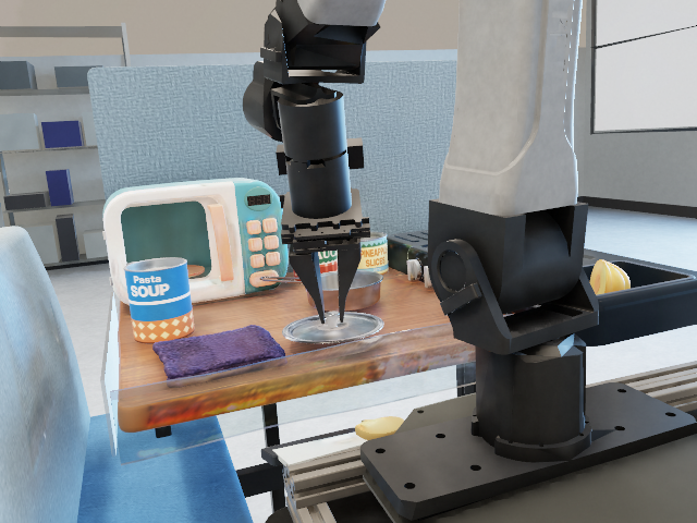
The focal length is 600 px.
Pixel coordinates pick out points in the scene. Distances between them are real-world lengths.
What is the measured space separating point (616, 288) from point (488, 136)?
0.34 metres

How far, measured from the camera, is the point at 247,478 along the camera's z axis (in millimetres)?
915

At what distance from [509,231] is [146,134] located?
25.82 inches

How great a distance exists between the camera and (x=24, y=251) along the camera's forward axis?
0.76 metres

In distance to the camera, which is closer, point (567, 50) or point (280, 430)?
point (567, 50)

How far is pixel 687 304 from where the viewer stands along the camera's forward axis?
0.57 m

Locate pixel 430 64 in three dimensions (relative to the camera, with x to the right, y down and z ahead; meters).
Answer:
(0.133, -0.317, 0.970)

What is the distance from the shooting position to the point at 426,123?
98.4cm

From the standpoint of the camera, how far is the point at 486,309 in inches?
12.63

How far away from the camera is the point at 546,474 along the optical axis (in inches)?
12.96

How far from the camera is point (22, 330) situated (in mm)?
618

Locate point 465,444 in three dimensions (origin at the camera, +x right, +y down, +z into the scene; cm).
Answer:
(6.9, 10.8, 35.6)

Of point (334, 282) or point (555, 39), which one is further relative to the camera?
point (334, 282)

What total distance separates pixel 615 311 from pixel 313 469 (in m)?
0.32

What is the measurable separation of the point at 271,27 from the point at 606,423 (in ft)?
1.25

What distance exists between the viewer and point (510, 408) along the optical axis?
33.5 cm

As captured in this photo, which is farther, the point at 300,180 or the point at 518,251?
the point at 300,180

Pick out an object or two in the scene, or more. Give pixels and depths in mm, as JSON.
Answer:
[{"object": "silver pot lid", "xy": [333, 327], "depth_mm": 578}]
